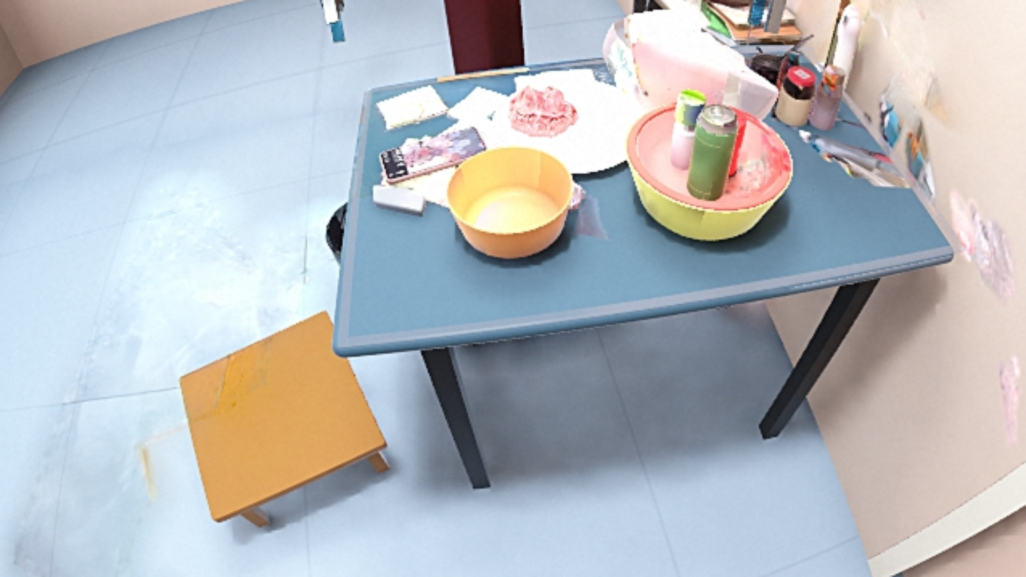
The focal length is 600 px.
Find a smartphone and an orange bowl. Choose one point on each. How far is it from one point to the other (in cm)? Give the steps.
Smartphone: at (423, 163), depth ≈ 93.1 cm
Orange bowl: at (526, 193), depth ≈ 87.2 cm
Gap in the image plane ≈ 16.6 cm
Depth gap = 93.1 − 87.2 = 5.9 cm
Total distance = √(gap in the image plane² + depth gap²) = √(16.6² + 5.9²) = 17.6 cm
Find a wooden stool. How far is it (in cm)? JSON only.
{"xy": [258, 441], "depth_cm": 118.7}
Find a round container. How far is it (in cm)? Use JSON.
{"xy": [650, 147], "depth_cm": 83.7}
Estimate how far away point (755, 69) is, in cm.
100.8
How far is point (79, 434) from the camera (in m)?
1.419
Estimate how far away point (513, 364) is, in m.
1.520
